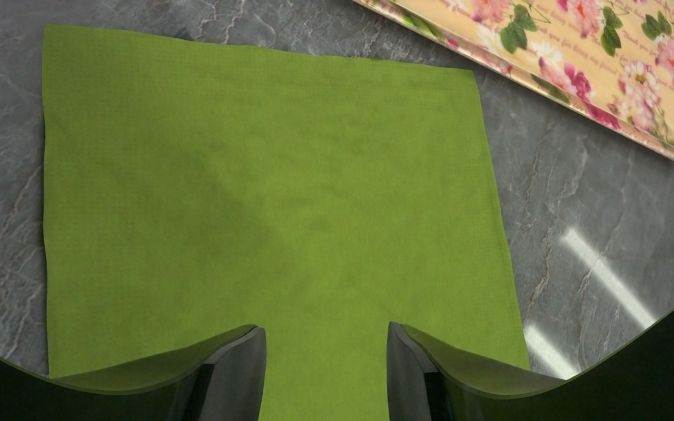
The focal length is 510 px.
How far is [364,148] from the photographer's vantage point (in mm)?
236

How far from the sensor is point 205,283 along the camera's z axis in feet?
0.628

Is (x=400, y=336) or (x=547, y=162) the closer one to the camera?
(x=400, y=336)

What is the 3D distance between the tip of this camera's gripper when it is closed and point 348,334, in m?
0.097

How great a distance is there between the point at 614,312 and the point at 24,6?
1.046 ft

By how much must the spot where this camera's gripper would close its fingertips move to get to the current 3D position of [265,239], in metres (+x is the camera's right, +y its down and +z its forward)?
(-0.025, -0.013, 0.085)

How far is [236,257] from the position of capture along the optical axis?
0.199 meters

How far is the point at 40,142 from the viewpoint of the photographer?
0.589 feet

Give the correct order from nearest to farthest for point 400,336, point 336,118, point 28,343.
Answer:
point 400,336 < point 28,343 < point 336,118

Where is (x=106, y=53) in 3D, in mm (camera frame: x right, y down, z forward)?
(-88, -60, 196)

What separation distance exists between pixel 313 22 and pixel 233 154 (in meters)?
0.080

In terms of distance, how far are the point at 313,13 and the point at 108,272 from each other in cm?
14.8

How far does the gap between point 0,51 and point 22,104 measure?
21 mm

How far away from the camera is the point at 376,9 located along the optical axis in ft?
0.778

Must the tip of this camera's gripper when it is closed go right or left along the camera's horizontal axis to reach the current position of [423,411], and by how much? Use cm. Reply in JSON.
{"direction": "right", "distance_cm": 1.7}

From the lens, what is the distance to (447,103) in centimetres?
26.6

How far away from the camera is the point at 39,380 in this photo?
0.036 meters

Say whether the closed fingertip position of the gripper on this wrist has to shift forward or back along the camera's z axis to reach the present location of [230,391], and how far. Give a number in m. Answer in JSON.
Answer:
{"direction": "back", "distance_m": 0.027}

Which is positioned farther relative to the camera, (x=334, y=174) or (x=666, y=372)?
(x=334, y=174)

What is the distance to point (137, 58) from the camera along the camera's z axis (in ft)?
0.657

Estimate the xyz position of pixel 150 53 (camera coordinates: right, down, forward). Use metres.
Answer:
(-0.074, -0.062, 0.203)

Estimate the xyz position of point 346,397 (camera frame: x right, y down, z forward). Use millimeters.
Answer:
(4, 76, 208)

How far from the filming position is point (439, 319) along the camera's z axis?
0.773 ft

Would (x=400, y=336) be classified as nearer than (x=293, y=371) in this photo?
Yes

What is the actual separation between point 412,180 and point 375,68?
57mm

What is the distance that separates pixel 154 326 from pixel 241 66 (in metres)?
0.111

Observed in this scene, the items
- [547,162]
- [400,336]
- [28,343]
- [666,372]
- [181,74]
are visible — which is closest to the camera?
[666,372]
